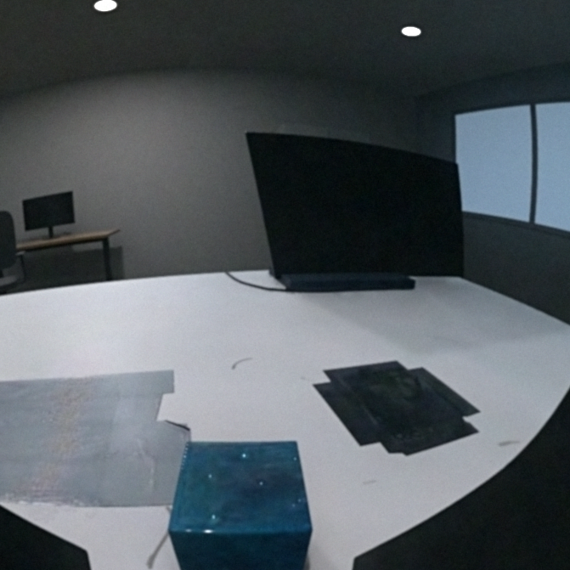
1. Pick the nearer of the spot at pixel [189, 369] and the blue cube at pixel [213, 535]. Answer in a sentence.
It's the blue cube at pixel [213, 535].
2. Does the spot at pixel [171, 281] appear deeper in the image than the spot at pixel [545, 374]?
yes
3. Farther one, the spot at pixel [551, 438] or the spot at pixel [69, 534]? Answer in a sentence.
The spot at pixel [69, 534] is further.
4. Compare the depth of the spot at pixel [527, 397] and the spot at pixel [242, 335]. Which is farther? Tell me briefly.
Farther: the spot at pixel [242, 335]
